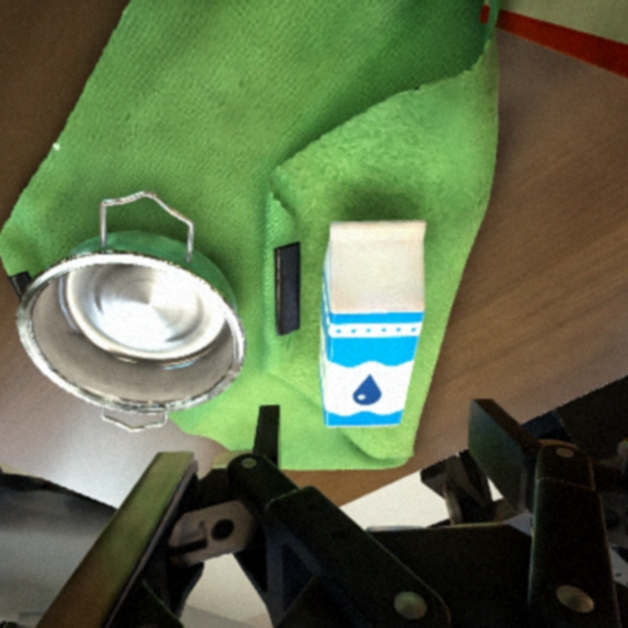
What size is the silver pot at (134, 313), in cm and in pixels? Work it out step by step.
Physical size: about 9.6 cm
Edge pixels: (69, 253), (224, 390)
Apparent size = sqrt((224 - 69)^2 + (390 - 253)^2) = 207 px
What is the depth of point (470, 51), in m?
0.16
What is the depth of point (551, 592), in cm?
6.9
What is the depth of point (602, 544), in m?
0.08
